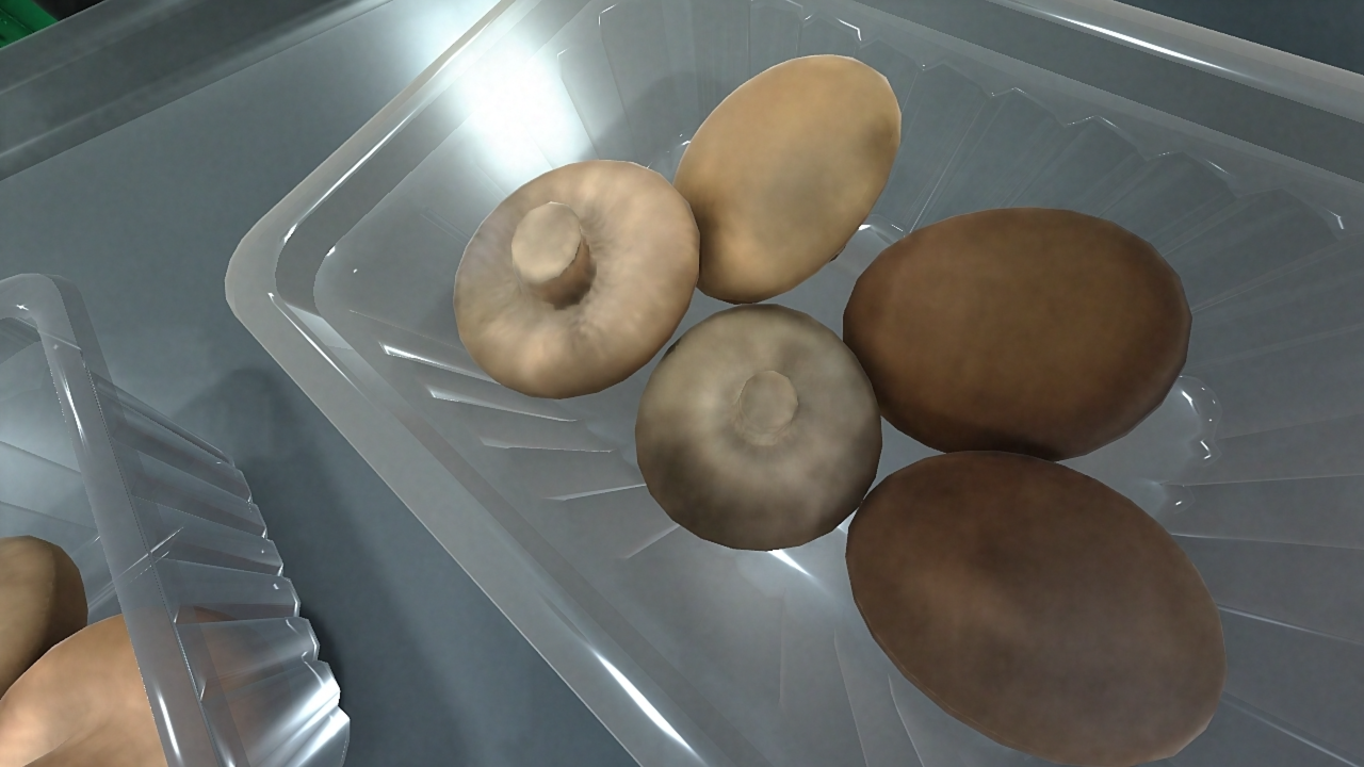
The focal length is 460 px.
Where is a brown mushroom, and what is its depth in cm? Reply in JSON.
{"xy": [745, 458], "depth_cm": 7.8}
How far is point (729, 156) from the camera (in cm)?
7.9
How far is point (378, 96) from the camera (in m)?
0.148
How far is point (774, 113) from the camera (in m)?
0.075
